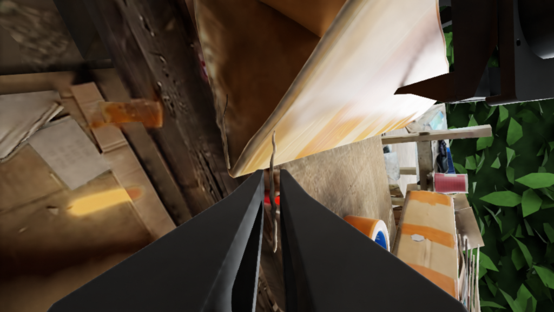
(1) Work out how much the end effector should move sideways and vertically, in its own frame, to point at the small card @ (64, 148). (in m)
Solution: left: 0.280, down: 0.076
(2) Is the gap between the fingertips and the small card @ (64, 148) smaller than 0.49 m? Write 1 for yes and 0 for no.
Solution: 1
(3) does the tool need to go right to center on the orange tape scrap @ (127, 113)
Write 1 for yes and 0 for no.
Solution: 0
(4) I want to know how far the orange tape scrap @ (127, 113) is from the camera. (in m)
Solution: 0.215
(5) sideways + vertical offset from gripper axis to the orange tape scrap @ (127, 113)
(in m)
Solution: left: 0.150, down: 0.013
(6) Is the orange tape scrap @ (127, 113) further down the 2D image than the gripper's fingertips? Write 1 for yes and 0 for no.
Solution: 0
